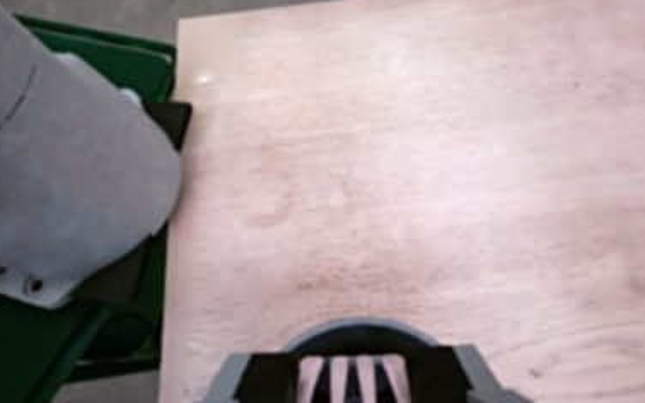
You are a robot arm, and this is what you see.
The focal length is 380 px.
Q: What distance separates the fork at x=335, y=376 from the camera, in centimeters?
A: Around 8 cm
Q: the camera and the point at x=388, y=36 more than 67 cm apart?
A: Nope
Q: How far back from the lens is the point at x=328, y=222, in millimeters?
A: Around 312 mm
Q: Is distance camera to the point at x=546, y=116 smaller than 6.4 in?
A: Nope
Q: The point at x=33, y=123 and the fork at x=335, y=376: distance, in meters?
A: Around 0.20 m
